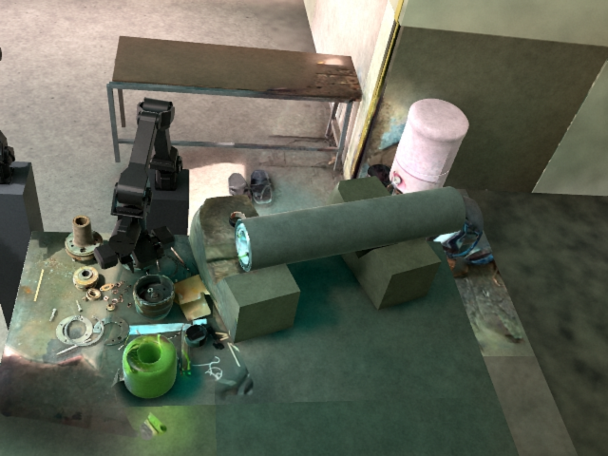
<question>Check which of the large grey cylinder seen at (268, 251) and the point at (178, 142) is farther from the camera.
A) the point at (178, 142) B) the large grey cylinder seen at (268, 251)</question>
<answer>A) the point at (178, 142)</answer>
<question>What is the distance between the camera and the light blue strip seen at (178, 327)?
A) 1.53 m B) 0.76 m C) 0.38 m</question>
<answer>A) 1.53 m</answer>
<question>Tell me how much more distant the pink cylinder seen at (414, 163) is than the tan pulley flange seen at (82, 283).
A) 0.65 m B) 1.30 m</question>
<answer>B) 1.30 m</answer>
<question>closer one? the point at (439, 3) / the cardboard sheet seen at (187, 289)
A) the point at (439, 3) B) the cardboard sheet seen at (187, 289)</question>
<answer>B) the cardboard sheet seen at (187, 289)</answer>
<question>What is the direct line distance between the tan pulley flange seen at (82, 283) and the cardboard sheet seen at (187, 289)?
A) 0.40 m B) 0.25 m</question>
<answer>B) 0.25 m</answer>
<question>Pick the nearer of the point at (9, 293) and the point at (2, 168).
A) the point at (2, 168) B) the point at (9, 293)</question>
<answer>A) the point at (2, 168)</answer>
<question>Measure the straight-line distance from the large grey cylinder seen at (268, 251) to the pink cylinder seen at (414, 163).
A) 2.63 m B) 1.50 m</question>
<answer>B) 1.50 m</answer>
